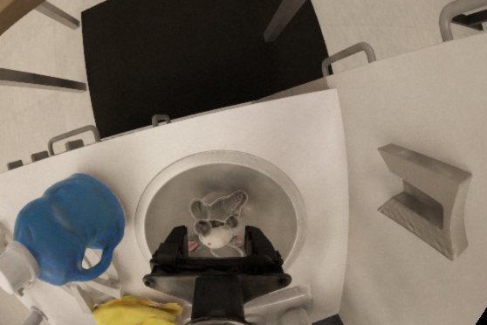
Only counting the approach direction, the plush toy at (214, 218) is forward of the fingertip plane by 0.027 m.
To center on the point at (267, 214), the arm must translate right.
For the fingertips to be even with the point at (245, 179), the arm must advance 0.040 m.
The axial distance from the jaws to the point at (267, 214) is 0.037 m.
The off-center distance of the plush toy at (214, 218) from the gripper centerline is 0.003 m left.
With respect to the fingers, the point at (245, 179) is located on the right.
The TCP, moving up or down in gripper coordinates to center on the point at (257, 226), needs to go 0.016 m down.
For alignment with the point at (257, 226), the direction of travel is right.
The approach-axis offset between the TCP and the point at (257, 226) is 0.043 m.
